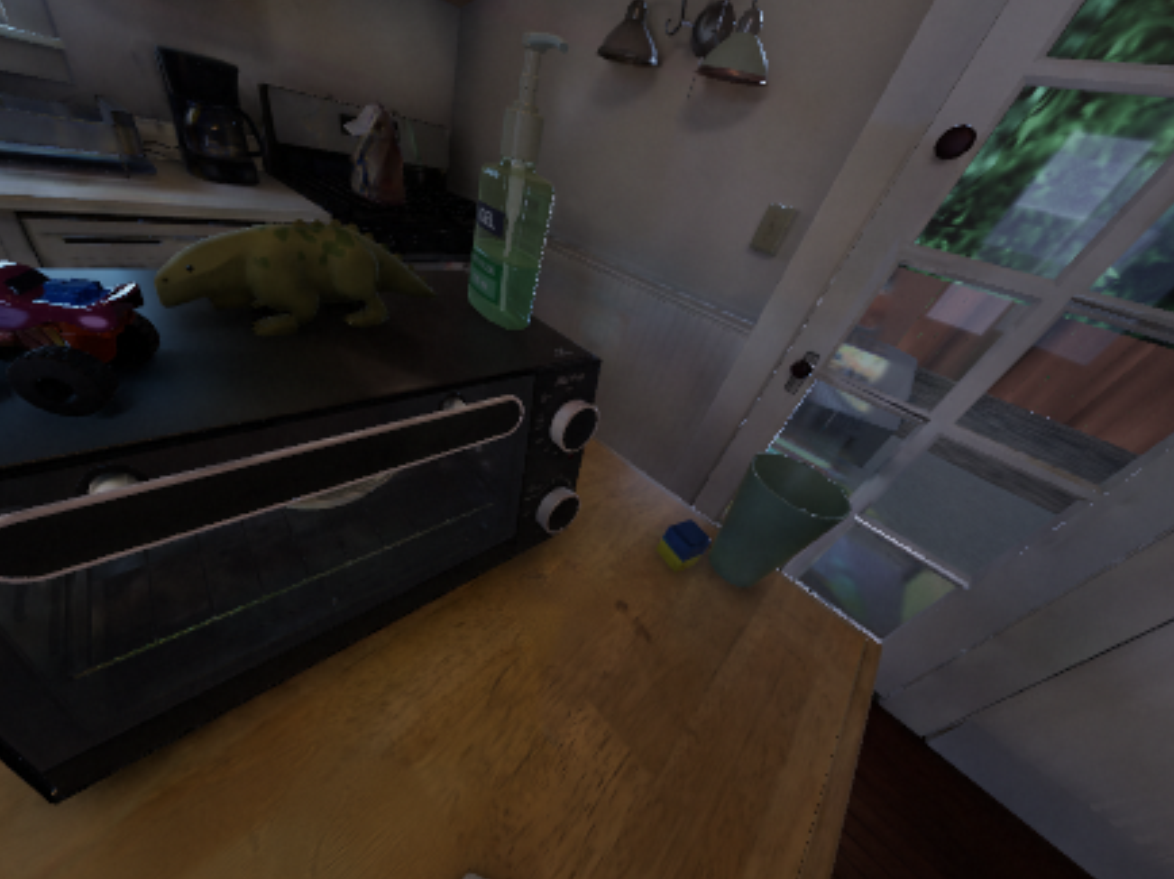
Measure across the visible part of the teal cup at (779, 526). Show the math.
Real span ≈ 13.9 cm
Edges: (750, 586), (811, 465)
Apparent span = √((811 - 750)² + (586 - 465)²) = 136 px
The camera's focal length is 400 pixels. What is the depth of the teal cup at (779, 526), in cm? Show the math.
Distance from the camera = focal length × real span / apparent span = 400 × 13.9 / 136 = 40.9 cm
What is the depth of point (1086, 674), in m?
0.99
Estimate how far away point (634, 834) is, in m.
0.25
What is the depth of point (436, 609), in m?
0.34
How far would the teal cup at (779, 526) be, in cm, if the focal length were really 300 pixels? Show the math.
Distance from the camera = focal length × real span / apparent span = 300 × 13.9 / 136 = 30.7 cm
